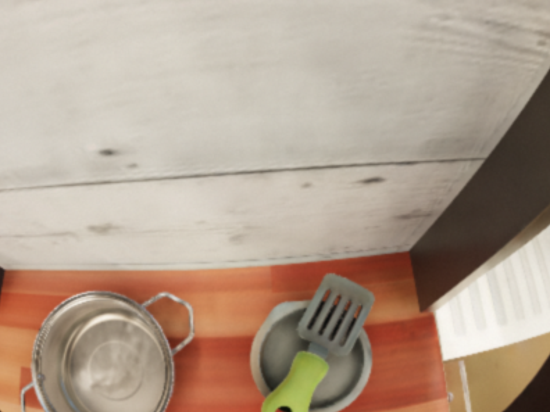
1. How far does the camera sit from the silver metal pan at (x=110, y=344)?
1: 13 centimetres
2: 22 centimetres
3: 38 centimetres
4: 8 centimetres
2
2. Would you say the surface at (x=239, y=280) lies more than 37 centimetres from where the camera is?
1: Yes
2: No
2
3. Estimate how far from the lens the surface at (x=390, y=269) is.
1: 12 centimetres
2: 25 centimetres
2
